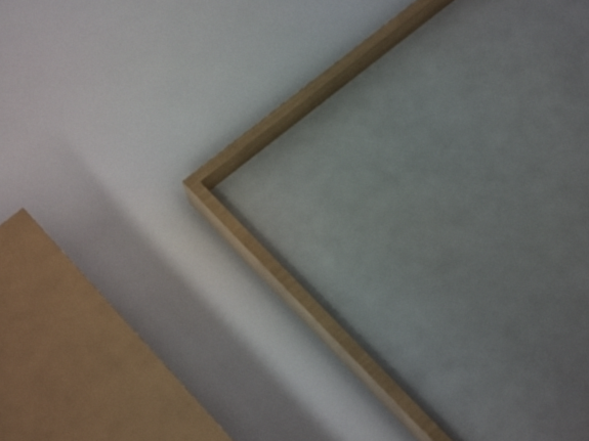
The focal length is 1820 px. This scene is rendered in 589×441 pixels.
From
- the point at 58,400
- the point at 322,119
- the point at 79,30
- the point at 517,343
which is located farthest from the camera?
the point at 79,30

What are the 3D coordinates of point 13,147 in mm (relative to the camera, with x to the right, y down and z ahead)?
(-67, -17, 436)

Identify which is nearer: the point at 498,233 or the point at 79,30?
the point at 498,233

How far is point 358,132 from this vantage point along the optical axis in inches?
16.53

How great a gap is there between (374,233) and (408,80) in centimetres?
4.1

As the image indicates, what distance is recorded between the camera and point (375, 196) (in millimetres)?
411

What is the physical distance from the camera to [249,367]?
1.318 feet

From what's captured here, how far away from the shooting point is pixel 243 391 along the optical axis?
0.399 metres

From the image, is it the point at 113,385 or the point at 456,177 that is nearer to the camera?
the point at 113,385

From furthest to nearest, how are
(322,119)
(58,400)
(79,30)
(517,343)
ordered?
(79,30), (322,119), (517,343), (58,400)

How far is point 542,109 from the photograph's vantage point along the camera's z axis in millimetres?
417

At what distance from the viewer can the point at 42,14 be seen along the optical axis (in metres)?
0.453

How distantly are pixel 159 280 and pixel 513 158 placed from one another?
0.085 metres

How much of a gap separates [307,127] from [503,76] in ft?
0.155

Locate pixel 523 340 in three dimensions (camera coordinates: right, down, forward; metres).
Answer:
(0.049, 0.026, 0.391)

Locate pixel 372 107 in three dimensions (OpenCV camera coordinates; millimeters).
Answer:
(18, -26, 423)

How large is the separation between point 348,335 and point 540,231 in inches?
1.97

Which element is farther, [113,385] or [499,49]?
[499,49]

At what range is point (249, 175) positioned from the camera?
418 mm

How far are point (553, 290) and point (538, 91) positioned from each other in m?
0.051

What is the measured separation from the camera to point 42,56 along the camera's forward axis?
0.447m

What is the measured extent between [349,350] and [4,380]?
74 mm

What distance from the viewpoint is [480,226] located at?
40.5 cm
